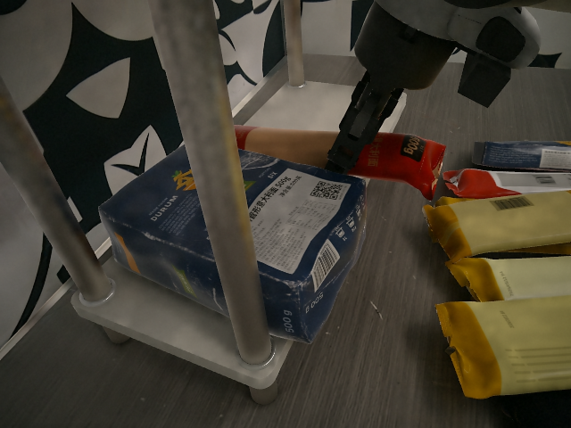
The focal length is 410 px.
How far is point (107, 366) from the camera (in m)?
0.382
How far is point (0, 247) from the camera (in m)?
0.421
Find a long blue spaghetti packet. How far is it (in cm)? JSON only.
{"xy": [538, 159], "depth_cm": 51.0}
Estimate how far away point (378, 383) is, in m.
0.355
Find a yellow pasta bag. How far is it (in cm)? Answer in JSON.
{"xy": [541, 227], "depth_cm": 41.0}
